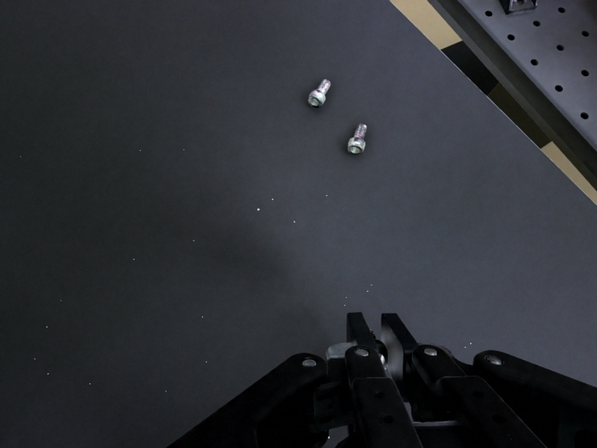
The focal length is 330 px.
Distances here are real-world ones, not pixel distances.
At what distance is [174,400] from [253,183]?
157 millimetres

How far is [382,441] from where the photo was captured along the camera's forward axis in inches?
2.76

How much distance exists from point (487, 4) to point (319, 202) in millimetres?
242

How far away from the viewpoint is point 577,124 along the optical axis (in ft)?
0.874

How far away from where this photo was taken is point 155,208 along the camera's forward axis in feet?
0.811

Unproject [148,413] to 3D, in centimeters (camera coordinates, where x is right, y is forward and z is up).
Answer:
(-9.6, 21.0, -12.0)

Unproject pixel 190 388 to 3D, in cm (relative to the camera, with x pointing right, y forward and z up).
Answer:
(-7.0, 21.5, -10.6)

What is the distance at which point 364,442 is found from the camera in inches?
2.91

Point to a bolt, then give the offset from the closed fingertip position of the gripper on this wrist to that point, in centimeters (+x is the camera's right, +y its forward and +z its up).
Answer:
[320,92], offset (-1.7, 10.0, 15.5)

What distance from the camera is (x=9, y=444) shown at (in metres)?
0.205

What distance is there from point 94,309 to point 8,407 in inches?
2.96

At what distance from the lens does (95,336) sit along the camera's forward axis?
22.3 cm

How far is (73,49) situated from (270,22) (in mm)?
172

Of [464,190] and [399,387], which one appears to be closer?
[399,387]

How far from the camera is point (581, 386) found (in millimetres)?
92

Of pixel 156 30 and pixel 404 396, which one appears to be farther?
pixel 156 30

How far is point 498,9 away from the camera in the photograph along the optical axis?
0.971 feet

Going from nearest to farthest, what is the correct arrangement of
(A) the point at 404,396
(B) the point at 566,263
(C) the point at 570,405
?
(C) the point at 570,405
(A) the point at 404,396
(B) the point at 566,263
